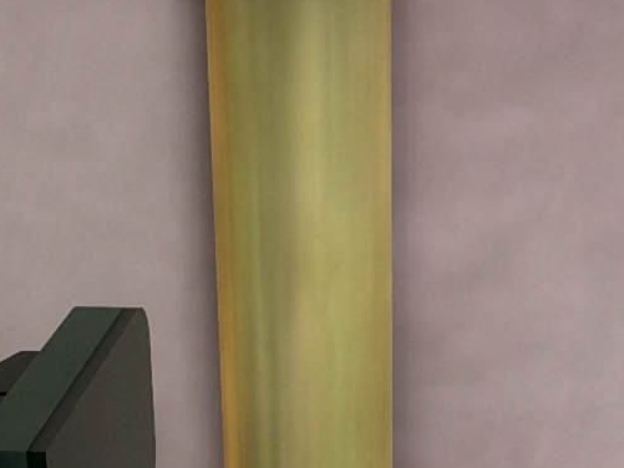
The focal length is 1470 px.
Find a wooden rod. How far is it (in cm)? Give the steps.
Location: (307, 286)
Endpoints: (216, 268), (390, 267)
Apparent size = √((390 - 216)² + (268 - 267)²) = 174 px
Physical size ≈ 2.5 cm
Distance = focal length · physical size / apparent size = 1470 · 2.5 / 174 = 21.1 cm
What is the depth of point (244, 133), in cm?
19.8
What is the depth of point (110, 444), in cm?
13.9
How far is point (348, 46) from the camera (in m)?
0.195
